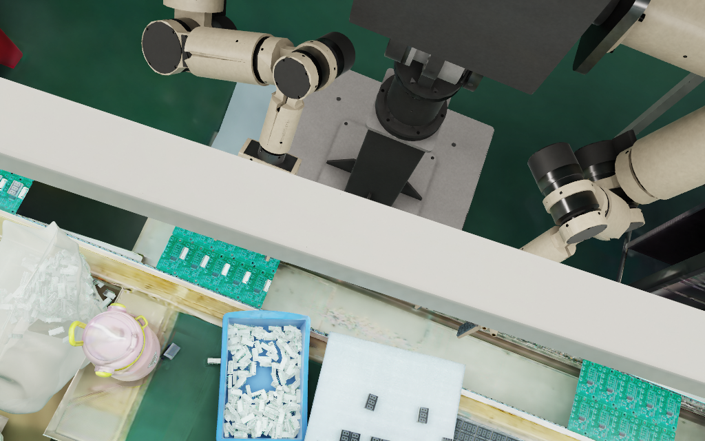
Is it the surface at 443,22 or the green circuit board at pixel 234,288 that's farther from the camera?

the green circuit board at pixel 234,288

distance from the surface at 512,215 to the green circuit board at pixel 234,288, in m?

around 1.152 m

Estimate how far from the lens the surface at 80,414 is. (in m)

around 1.037 m

